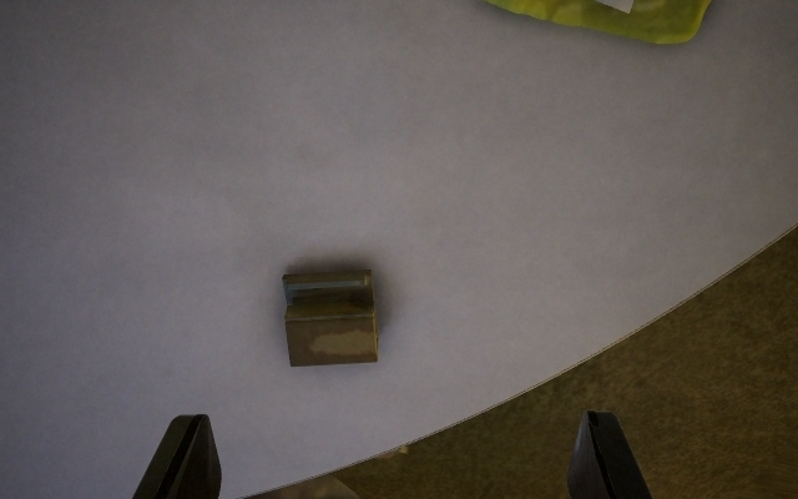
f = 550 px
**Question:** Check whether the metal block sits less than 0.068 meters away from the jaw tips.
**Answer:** No.

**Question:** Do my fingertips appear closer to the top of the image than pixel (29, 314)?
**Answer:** No.

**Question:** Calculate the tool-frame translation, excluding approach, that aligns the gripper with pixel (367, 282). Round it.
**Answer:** Left: 0.01 meters / down: 0.05 meters.

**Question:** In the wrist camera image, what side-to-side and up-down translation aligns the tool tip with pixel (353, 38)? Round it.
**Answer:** Left: 0.02 meters / up: 0.06 meters.

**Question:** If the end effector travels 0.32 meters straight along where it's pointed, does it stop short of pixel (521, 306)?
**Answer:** No.

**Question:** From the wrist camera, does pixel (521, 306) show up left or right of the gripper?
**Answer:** Right.

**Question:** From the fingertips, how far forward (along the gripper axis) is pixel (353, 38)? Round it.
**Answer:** Roughly 0.14 meters.

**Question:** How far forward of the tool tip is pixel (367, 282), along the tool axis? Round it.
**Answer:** Roughly 0.13 meters.

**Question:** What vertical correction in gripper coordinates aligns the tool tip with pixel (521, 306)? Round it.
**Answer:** Down: 0.07 meters.

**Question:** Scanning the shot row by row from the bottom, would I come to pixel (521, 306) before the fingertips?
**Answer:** No.

